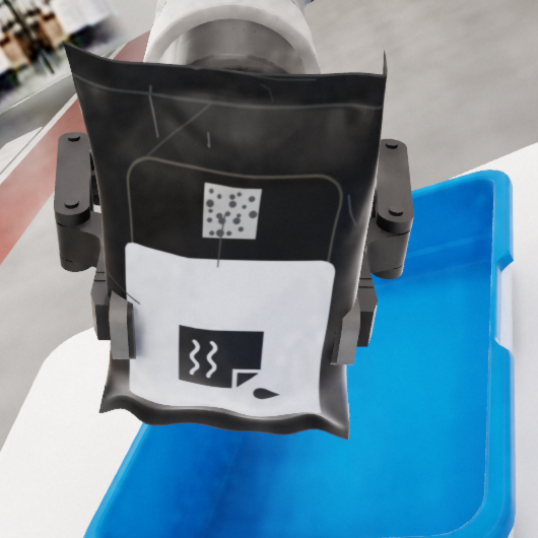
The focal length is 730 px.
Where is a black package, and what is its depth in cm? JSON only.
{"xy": [247, 159], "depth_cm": 17.7}
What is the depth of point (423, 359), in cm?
51.2
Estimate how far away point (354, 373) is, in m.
0.537
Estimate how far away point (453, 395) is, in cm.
46.9
